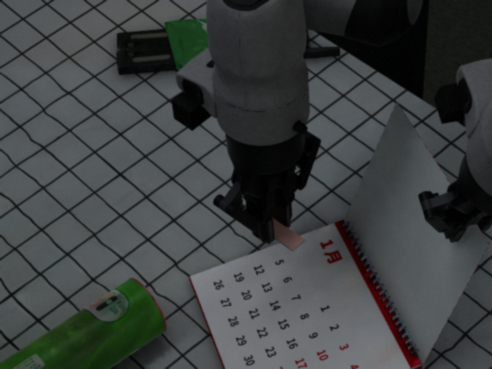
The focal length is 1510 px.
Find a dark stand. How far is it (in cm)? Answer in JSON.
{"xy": [143, 57], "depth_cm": 179.6}
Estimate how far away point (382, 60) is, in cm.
203.0
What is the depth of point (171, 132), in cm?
173.9
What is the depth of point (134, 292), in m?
1.514
